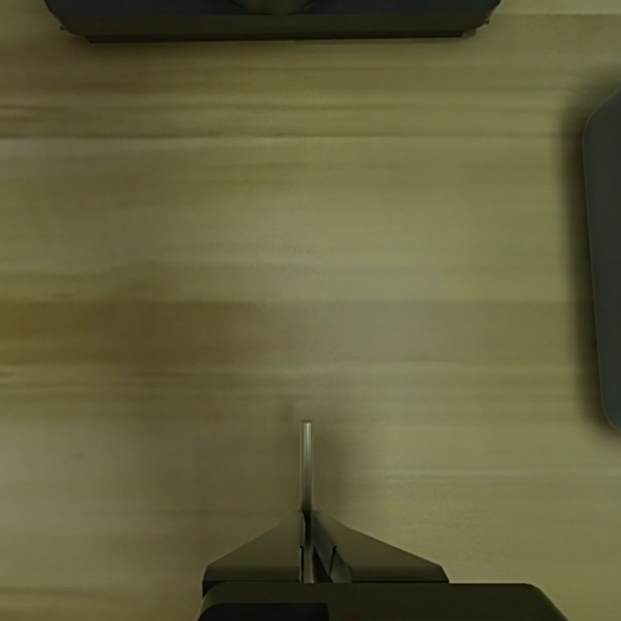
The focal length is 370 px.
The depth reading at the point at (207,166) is 7.3 inches.
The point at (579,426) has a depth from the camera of 7.8 inches.
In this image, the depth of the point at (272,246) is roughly 7.4 inches.
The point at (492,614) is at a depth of 2.6 inches.
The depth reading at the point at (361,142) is 7.5 inches.
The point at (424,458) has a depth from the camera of 7.6 inches.
